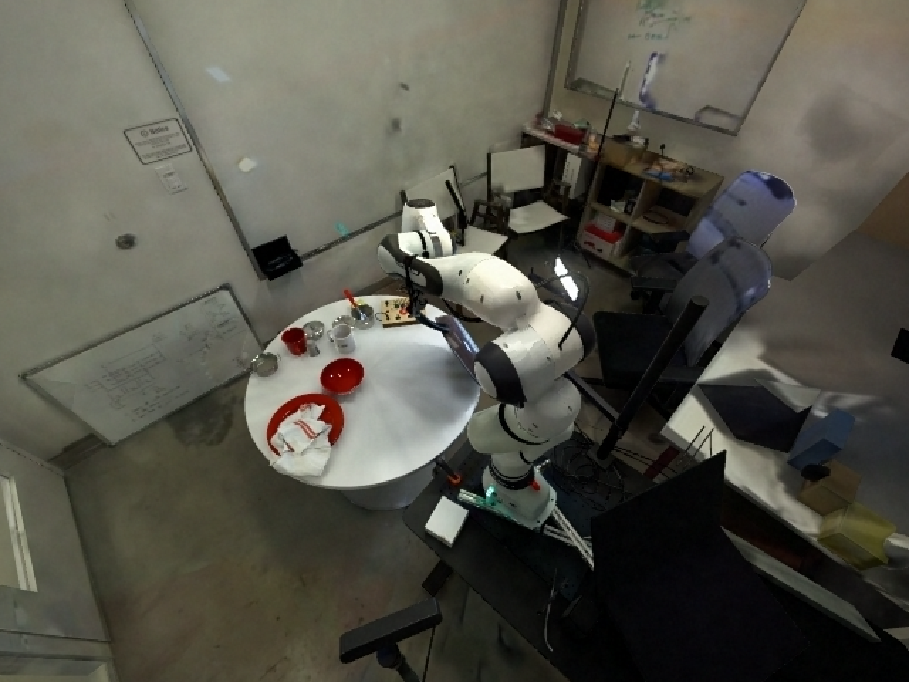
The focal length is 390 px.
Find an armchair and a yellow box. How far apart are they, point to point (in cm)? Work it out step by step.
Armchair: at (524, 225), depth ≈ 287.1 cm
Yellow box: at (859, 543), depth ≈ 104.3 cm
Gap in the image plane ≈ 151.7 cm
Depth gap = 287.1 - 104.3 = 182.8 cm
Distance = √(gap in the image plane² + depth gap²) = √(151.7² + 182.8²) = 237.5 cm
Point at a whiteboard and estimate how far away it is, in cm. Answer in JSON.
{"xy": [164, 363], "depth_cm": 205.6}
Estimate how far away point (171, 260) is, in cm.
183.6
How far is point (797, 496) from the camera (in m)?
1.21
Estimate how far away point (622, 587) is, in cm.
93.3
